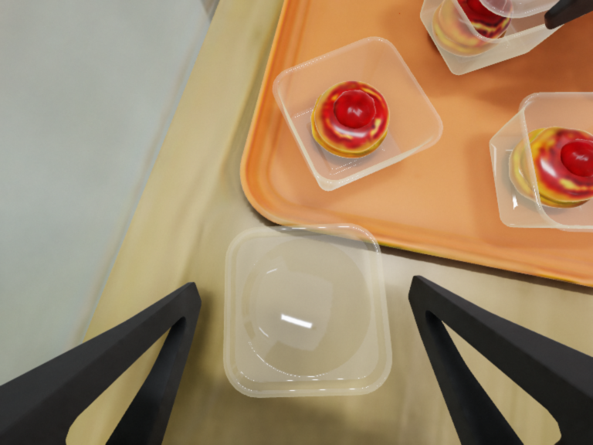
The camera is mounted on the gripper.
Could you estimate how far the round red pastry at 364,111 is from the camera?
12.0 cm
Estimate the camera's range to the spot at 548,238.
12.9 cm
Distance of the spot at 548,238 relative to the round red pastry at 364,111?
12.4 cm
Estimate the camera's range to the clear container lid at 310,331.
12.3 cm
which is deeper the spot at 320,222 or the spot at 223,157
The spot at 223,157
